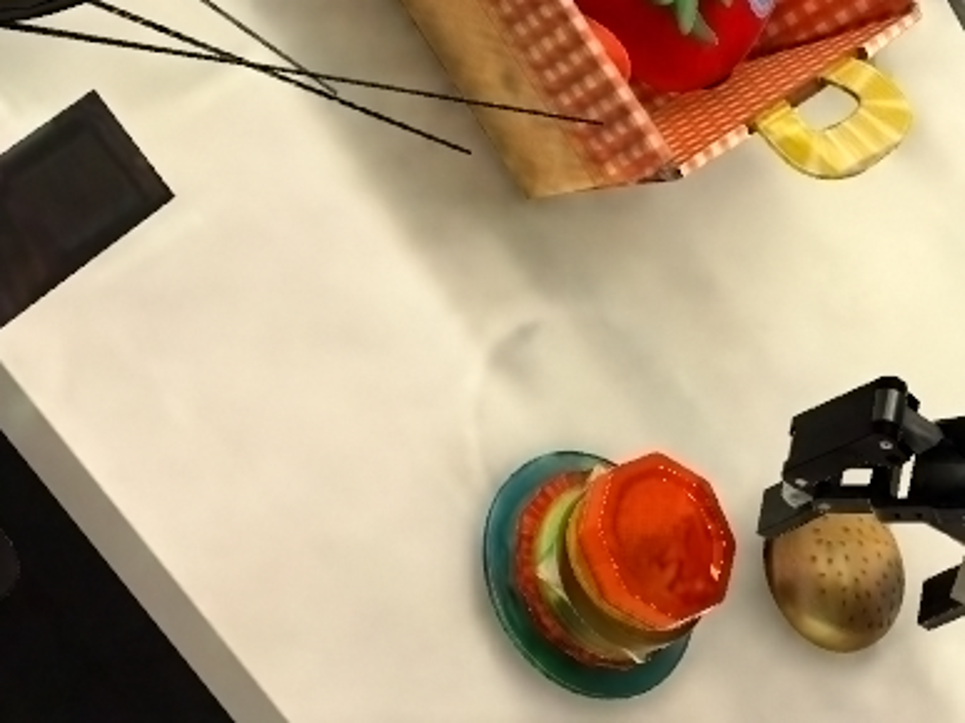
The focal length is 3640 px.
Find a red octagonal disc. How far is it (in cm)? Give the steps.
Location: (659, 512)
Opposite edges: (623, 464), (690, 620)
Apparent size = √((690 − 623)² + (620 − 464)²) = 170 px
True size ≈ 6.3 cm
Depth = focal length × true size ÷ apparent size = 3640 × 6.3 ÷ 170 = 134.9 cm
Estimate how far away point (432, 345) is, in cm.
139.8
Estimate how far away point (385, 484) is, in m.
1.357
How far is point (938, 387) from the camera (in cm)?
157.4
